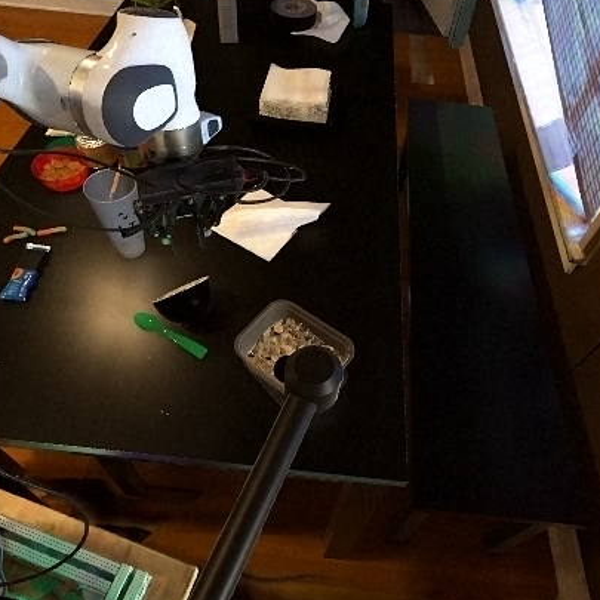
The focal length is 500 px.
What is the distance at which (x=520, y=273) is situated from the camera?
146.0 centimetres

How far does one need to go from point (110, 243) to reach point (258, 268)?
1.052 ft

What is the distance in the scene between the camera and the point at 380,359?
36.64 inches

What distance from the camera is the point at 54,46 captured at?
0.564 metres

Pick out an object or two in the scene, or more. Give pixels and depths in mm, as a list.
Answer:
- clear container (319, 331): 890 mm
- white napkin (271, 218): 1113 mm
- bowl (182, 308): 883 mm
- bench (495, 378): 1250 mm

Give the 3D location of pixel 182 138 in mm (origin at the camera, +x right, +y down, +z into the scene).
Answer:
(-152, -211, 652)

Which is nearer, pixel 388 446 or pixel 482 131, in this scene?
pixel 388 446

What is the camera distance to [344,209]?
45.81 inches

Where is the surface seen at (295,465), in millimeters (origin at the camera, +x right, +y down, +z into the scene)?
(-6, 265, 809)

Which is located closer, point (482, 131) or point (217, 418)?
point (217, 418)

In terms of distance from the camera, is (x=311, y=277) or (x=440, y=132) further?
(x=440, y=132)

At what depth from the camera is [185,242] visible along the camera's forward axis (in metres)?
1.082

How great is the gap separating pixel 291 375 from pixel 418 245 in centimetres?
135.5

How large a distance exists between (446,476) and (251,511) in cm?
101.4

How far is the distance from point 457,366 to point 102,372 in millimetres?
833

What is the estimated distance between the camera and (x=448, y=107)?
1961 millimetres

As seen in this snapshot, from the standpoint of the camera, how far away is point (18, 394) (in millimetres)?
863

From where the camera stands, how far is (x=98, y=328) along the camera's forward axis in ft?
3.106
